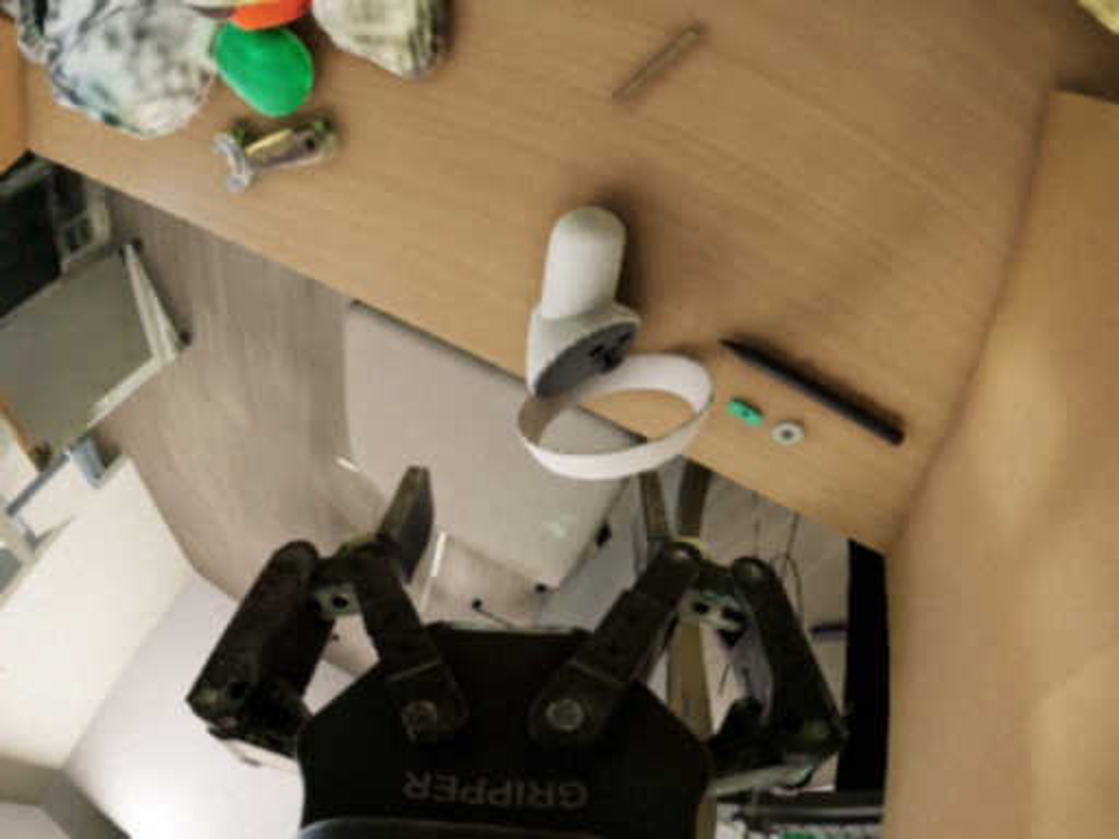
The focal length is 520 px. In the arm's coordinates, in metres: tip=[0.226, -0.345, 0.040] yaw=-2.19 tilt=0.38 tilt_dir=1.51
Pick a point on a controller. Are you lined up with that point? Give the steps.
Controller: at (573, 304)
Spot straight below the gripper: (610, 321)
Error right in the picture ~ -0.020 m
Error up in the picture ~ 0.007 m
Picture right, in the arm's axes = (cos(yaw), sin(yaw)) = (cos(-2.19), sin(-2.19)) = (-0.580, -0.814)
Picture up, in the arm's axes = (-sin(yaw), cos(yaw)) = (0.814, -0.580)
Move = error right * picture right + error up * picture up = -0.020 * (-0.580, -0.814) + 0.007 * (0.814, -0.580) = (0.017, 0.012) m
Goal = tip + move = (0.226, -0.345) + (0.017, 0.012) = (0.243, -0.333) m
Length of the move = sqrt(0.017**2 + 0.012**2) = 0.021 m
Lined up (within 0.02 m)? 0.021 >= 0.02, so no
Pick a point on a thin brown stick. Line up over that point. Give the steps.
Thin brown stick: at (687, 33)
Spot straight below the gripper: (610, 321)
Error right in the picture ~ 0.021 m
Error up in the picture ~ 0.141 m
Picture right, in the arm's axes = (cos(yaw), sin(yaw)) = (cos(-2.19), sin(-2.19)) = (-0.580, -0.814)
Picture up, in the arm's axes = (-sin(yaw), cos(yaw)) = (0.814, -0.580)
Move = error right * picture right + error up * picture up = 0.021 * (-0.580, -0.814) + 0.141 * (0.814, -0.580) = (0.103, -0.099) m
Goal = tip + move = (0.226, -0.345) + (0.103, -0.099) = (0.329, -0.444) m
Length of the move = sqrt(0.103**2 + (-0.099)**2) = 0.143 m
Already lined up (within 0.02 m)? 0.143 >= 0.02, so no
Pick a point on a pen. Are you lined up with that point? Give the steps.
Pen: at (838, 403)
Spot straight below the gripper: (610, 321)
Error right in the picture ~ 0.134 m
Error up in the picture ~ -0.040 m
Picture right, in the arm's axes = (cos(yaw), sin(yaw)) = (cos(-2.19), sin(-2.19)) = (-0.580, -0.814)
Picture up, in the arm's axes = (-sin(yaw), cos(yaw)) = (0.814, -0.580)
Move = error right * picture right + error up * picture up = 0.134 * (-0.580, -0.814) + (-0.040) * (0.814, -0.580) = (-0.110, -0.086) m
Goal = tip + move = (0.226, -0.345) + (-0.110, -0.086) = (0.116, -0.431) m
Length of the move = sqrt((-0.110)**2 + (-0.086)**2) = 0.140 m
Lined up (within 0.02 m)? 0.140 >= 0.02, so no
